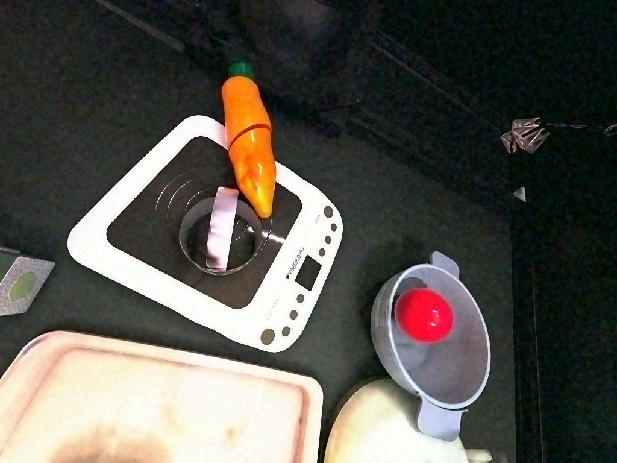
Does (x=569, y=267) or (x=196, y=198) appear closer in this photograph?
(x=196, y=198)

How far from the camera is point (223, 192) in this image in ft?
0.422

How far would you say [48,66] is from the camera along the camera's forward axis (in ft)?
0.674

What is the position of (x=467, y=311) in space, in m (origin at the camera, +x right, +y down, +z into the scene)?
(0.166, 0.083, 0.243)

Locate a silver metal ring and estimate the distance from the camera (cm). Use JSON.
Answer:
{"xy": [219, 229], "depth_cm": 12.0}

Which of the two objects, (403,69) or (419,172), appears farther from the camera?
(403,69)

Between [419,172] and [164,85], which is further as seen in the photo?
[419,172]

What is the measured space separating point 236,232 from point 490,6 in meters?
0.437

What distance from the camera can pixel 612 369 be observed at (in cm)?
25.1

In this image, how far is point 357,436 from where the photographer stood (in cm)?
18.3

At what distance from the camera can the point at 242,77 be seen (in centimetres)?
18.5

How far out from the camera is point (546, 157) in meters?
0.394

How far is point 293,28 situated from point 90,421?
348 millimetres

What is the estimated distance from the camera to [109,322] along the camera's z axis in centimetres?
17.7

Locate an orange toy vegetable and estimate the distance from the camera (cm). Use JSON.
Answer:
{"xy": [245, 154], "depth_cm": 17.6}

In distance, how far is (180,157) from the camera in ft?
0.627

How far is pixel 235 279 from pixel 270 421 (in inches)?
4.88

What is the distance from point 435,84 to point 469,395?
43.8 cm

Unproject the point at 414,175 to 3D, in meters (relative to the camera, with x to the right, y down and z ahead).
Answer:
(0.151, -0.080, 0.331)
